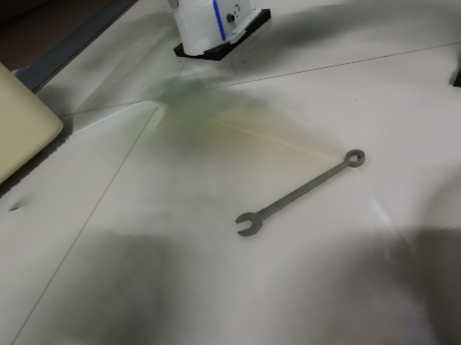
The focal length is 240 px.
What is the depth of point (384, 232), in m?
0.227
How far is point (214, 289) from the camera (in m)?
0.243
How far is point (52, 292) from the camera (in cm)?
30.1
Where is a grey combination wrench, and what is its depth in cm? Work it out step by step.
Position in the image: (268, 209)
Opposite edges: (252, 221), (364, 155)
Size in pixels = √((364 - 252)² + (221 - 155)²) = 130 px
Actual size ≈ 14.7 cm
Depth = focal length · actual size / size in pixels = 240 · 14.7 / 130 = 27.1 cm
